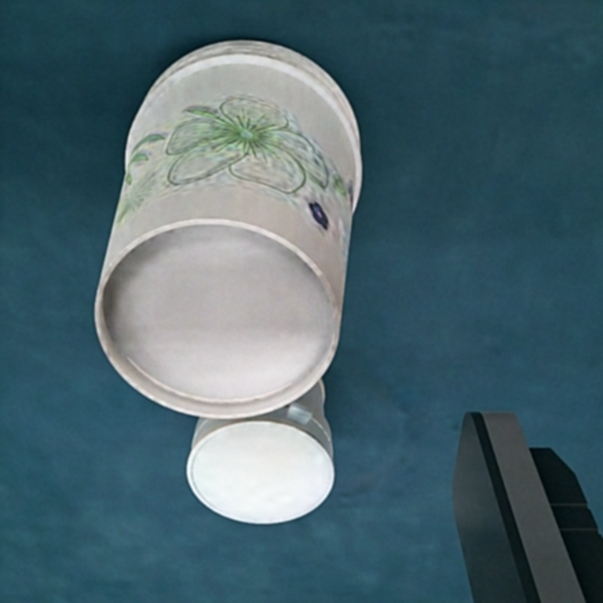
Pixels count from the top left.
The surface at 268,230 is at a depth of 14cm.
The range from the camera to the surface at 137,268 is 15cm.
The depth of the surface at 470,210 is 25cm.
